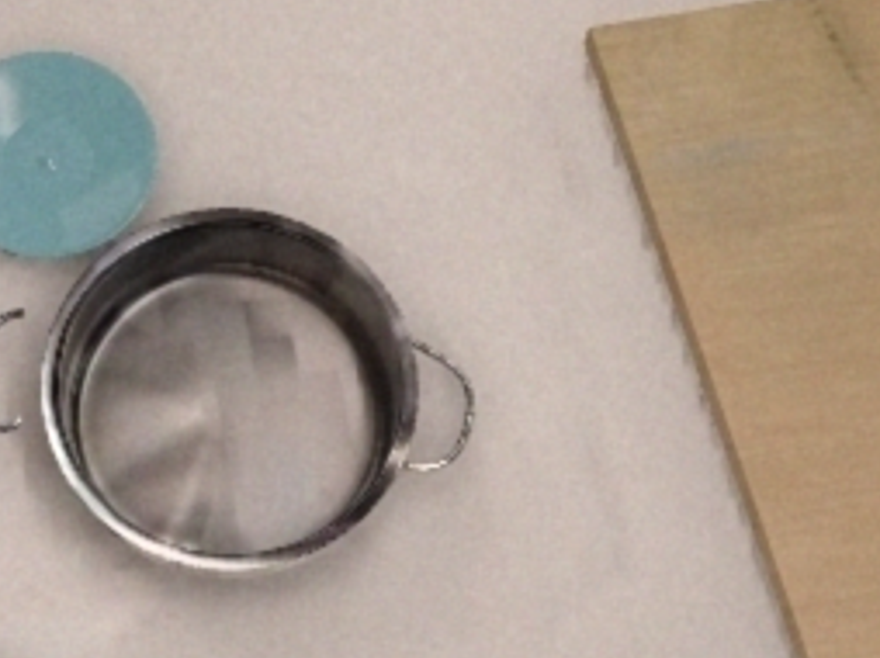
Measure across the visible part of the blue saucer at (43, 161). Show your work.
True size ≈ 6.0 cm
Opposite edges: (46, 51), (46, 258)
Apparent size = 258 - 51 = 207 px
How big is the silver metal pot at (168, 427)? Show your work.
True size ≈ 9.7 cm
Opposite edges: (97, 518), (374, 270)
Apparent size = √((374 - 97)² + (518 - 270)²) = 372 px
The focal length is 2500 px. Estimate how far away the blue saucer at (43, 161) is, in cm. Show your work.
Depth = focal length · true size / apparent size = 2500 · 6.0 / 207 = 72.5 cm
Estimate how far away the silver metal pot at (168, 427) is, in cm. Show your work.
Depth = focal length · true size / apparent size = 2500 · 9.7 / 372 = 65.2 cm
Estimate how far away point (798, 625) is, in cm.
66.2
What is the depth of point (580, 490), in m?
0.676
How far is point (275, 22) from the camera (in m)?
0.701
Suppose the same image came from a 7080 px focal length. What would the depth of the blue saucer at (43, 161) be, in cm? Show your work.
Depth = focal length · true size / apparent size = 7080 · 6.0 / 207 = 205.2 cm
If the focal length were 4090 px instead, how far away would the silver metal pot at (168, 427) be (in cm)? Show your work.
Depth = focal length · true size / apparent size = 4090 · 9.7 / 372 = 106.6 cm
